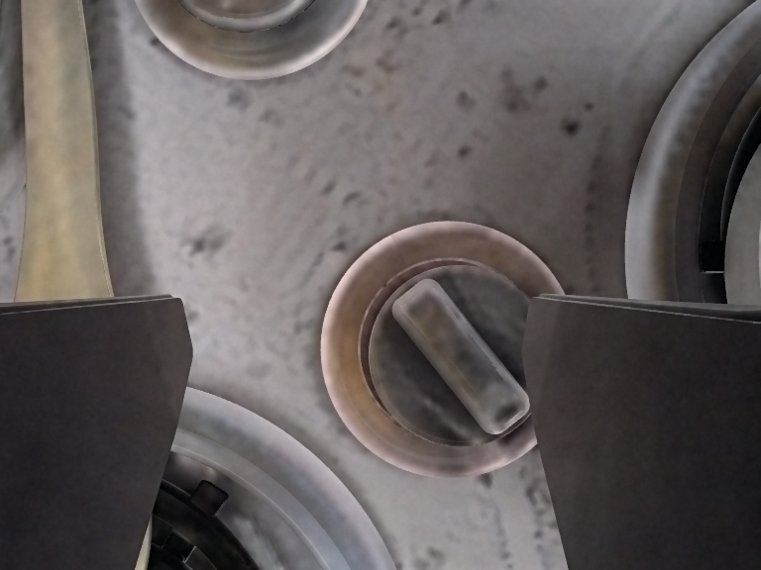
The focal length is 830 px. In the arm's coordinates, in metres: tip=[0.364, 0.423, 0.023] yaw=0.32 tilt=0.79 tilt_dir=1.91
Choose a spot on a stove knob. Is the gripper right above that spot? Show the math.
Stove knob: pixel (454, 362)
Spot straight below the gripper: (370, 322)
Error right in the image ≈ 0.016 m
Error up in the image ≈ -0.007 m
Image right, in the arm's axes = (cos(yaw), sin(yaw)) = (cos(0.32), sin(0.32)) = (0.949, 0.315)
Image up, in the arm's axes = (-sin(yaw), cos(yaw)) = (-0.315, 0.949)
Move = error right × image right + error up × image up = 0.016 × (0.949, 0.315) + (-0.007) × (-0.315, 0.949) = (0.017, -0.002) m
Goal = tip + move = (0.364, 0.423) + (0.017, -0.002) = (0.381, 0.421) m
Distance to move = √(0.017² + (-0.002)²) = 0.017 m
Lined up (within 0.02 m)? 0.017 < 0.02, so yes
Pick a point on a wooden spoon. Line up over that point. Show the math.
Wooden spoon: pixel (73, 241)
Spot straight below the gripper: (370, 322)
Error right in the image ≈ -0.057 m
Error up in the image ≈ 0.016 m
Image right, in the arm's axes = (cos(yaw), sin(yaw)) = (cos(0.32), sin(0.32)) = (0.949, 0.315)
Image up, in the arm's axes = (-sin(yaw), cos(yaw)) = (-0.315, 0.949)
Move = error right × image right + error up × image up = -0.057 × (0.949, 0.315) + 0.016 × (-0.315, 0.949) = (-0.059, -0.003) m
Goal = tip + move = (0.364, 0.423) + (-0.059, -0.003) = (0.305, 0.420) m
Distance to move = √((-0.059)² + (-0.003)²) = 0.059 m
Lined up to begin with (within 0.02 m)? 0.059 ≥ 0.02, so no
